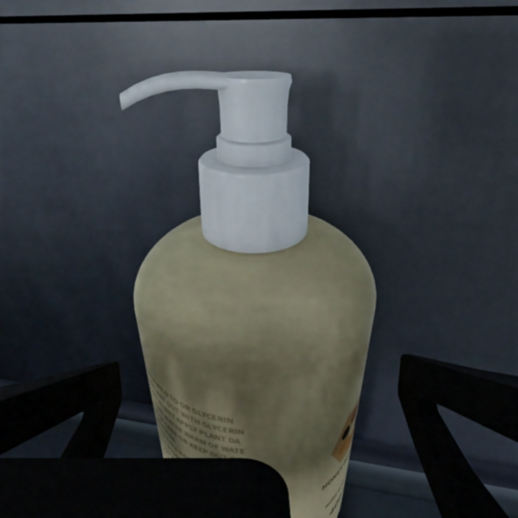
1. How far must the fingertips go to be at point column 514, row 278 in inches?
Around 3.9 inches to point column 514, row 278.
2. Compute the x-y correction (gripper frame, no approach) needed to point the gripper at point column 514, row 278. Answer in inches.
Shift 3.6 inches right and 1.0 inches up.
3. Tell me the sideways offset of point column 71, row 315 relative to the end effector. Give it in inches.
Something like 3.7 inches left.
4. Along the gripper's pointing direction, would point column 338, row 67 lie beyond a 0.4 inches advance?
yes
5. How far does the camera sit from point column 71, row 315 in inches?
About 8.0 inches from the camera.
